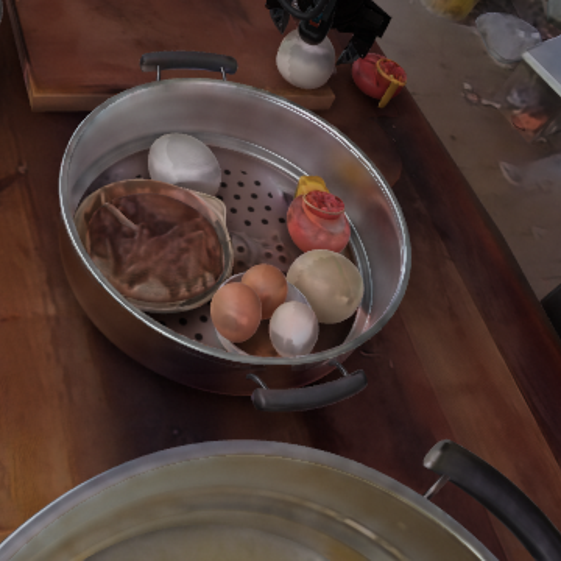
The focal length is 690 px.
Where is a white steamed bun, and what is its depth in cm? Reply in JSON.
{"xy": [304, 59], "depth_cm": 87.1}
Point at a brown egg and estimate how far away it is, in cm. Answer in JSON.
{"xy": [237, 301], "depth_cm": 61.0}
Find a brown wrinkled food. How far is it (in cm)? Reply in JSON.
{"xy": [156, 234], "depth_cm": 69.0}
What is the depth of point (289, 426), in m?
0.648
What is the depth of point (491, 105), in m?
2.563
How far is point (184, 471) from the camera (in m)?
0.378
